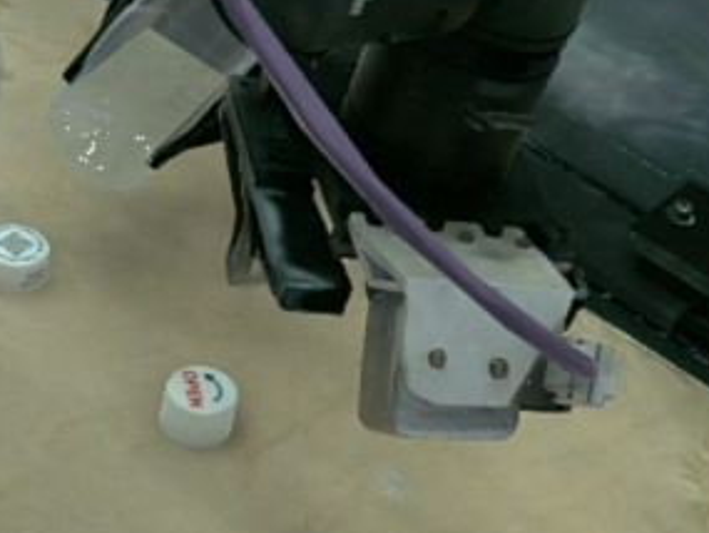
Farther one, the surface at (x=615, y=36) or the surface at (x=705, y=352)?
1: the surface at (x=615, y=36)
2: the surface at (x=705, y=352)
1
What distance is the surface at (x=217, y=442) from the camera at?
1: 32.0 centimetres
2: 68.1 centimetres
2
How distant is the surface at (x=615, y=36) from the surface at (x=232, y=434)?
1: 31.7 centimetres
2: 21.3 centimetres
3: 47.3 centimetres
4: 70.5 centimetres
3
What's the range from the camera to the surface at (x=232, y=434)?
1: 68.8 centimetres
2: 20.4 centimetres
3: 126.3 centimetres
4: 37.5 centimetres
1
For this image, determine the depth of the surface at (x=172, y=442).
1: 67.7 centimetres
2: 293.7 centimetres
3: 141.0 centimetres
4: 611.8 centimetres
1
